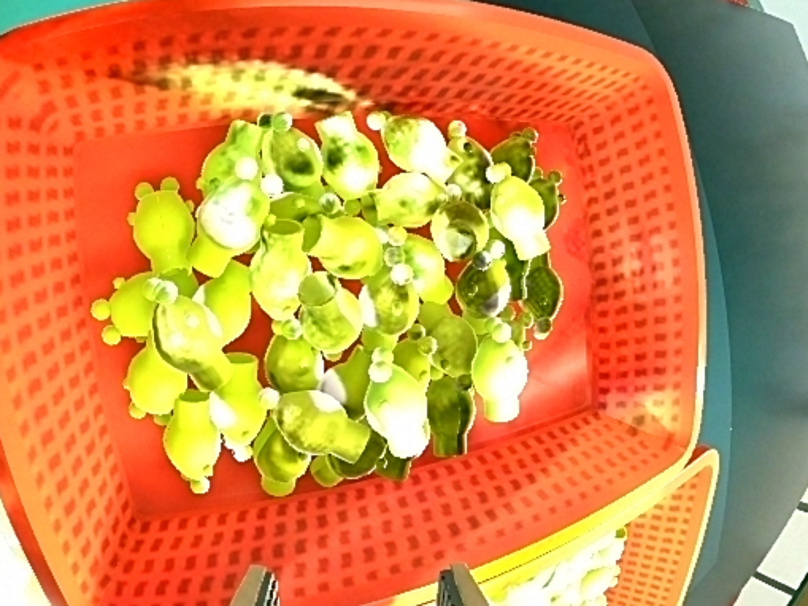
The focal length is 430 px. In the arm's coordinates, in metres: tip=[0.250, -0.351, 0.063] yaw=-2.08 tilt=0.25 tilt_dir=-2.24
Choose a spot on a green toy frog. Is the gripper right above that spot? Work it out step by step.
Green toy frog: at (391, 387)
Going straight down, the gripper lands at: (299, 451)
Offset right in the image ≈ 0.042 m
Offset up in the image ≈ 0.034 m
Image right, in the arm's axes = (cos(yaw), sin(yaw)) = (cos(-2.08), sin(-2.08)) = (-0.487, -0.873)
Image up, in the arm's axes = (-sin(yaw), cos(yaw)) = (0.873, -0.487)
Move = offset right × image right + offset up × image up = 0.042 × (-0.487, -0.873) + 0.034 × (0.873, -0.487) = (0.009, -0.053) m
Goal = tip + move = (0.250, -0.351) + (0.009, -0.053) = (0.259, -0.404) m
Length of the move = √(0.009² + (-0.053)²) = 0.054 m
Lined up (within 0.02 m)? 0.054 ≥ 0.02, so no
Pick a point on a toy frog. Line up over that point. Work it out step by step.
Toy frog: at (399, 292)
Going straight down, the gripper lands at: (299, 451)
Offset right in the image ≈ 0.048 m
Offset up in the image ≈ 0.077 m
Image right, in the arm's axes = (cos(yaw), sin(yaw)) = (cos(-2.08), sin(-2.08)) = (-0.487, -0.873)
Image up, in the arm's axes = (-sin(yaw), cos(yaw)) = (0.873, -0.487)
Move = offset right × image right + offset up × image up = 0.048 × (-0.487, -0.873) + 0.077 × (0.873, -0.487) = (0.044, -0.079) m
Goal = tip + move = (0.250, -0.351) + (0.044, -0.079) = (0.294, -0.430) m
Length of the move = √(0.044² + (-0.079)²) = 0.090 m
Lined up before moving (within 0.02 m)? 0.090 ≥ 0.02, so no
